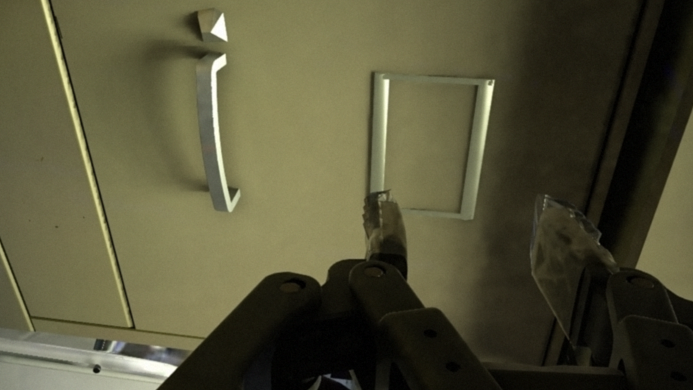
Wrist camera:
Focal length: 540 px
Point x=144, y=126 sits 326 mm from the camera.
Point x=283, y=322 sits 107 mm from the camera.
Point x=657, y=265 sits 268 mm from the camera.
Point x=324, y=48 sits 285 mm from the camera.
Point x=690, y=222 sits 253 mm from the camera.
